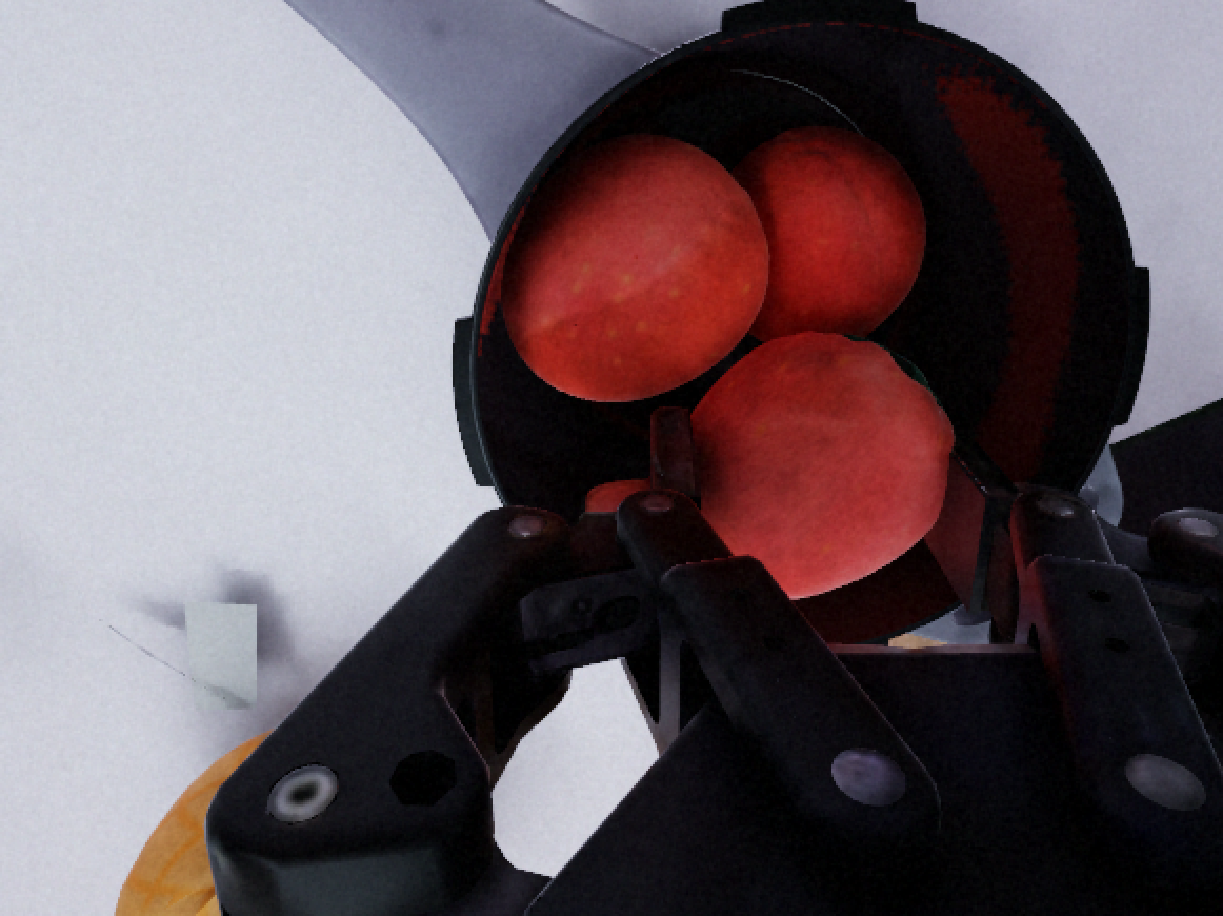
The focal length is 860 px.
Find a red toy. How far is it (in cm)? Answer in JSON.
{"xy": [590, 289], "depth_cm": 14.2}
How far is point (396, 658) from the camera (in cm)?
9.0
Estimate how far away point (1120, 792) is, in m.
0.07
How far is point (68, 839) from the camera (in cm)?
26.1
